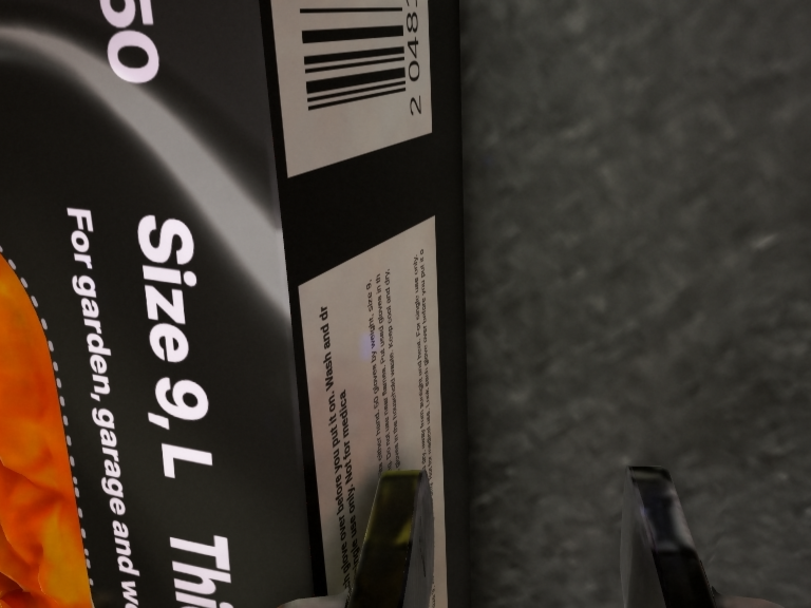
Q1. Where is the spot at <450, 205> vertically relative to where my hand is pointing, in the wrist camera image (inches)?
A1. 1.8 inches up.

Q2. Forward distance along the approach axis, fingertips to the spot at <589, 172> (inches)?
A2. 1.0 inches.

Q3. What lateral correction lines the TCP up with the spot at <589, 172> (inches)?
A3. 0.4 inches to the right.

